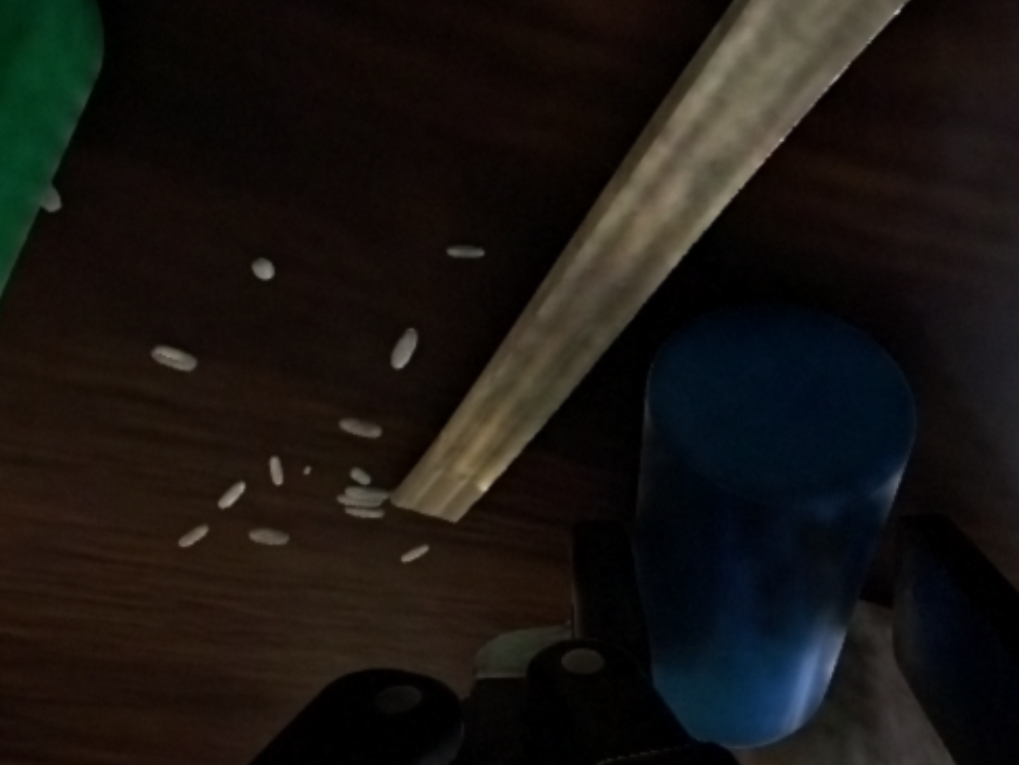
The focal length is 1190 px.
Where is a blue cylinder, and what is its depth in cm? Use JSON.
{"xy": [797, 458], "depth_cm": 12.7}
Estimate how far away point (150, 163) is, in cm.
12.9
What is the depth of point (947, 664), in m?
0.142
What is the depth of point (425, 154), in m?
0.128
